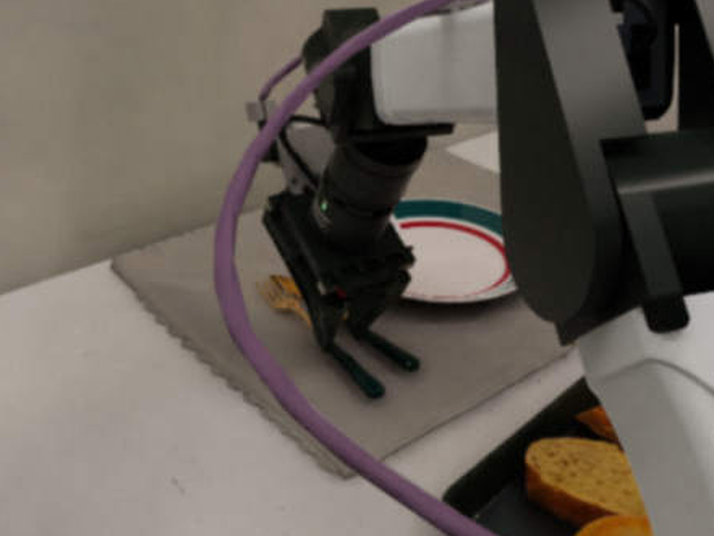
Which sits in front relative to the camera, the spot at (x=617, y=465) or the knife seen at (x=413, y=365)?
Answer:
the spot at (x=617, y=465)
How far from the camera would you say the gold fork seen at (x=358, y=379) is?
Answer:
roughly 69.5 cm
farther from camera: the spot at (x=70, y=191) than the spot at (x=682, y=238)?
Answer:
yep
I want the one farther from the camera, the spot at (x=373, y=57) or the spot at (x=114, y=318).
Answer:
the spot at (x=114, y=318)
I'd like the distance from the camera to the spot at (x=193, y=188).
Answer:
roughly 92.6 cm
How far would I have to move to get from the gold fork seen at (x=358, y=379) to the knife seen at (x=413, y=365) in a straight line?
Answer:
roughly 4.9 cm
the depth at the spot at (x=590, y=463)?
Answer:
roughly 60.5 cm
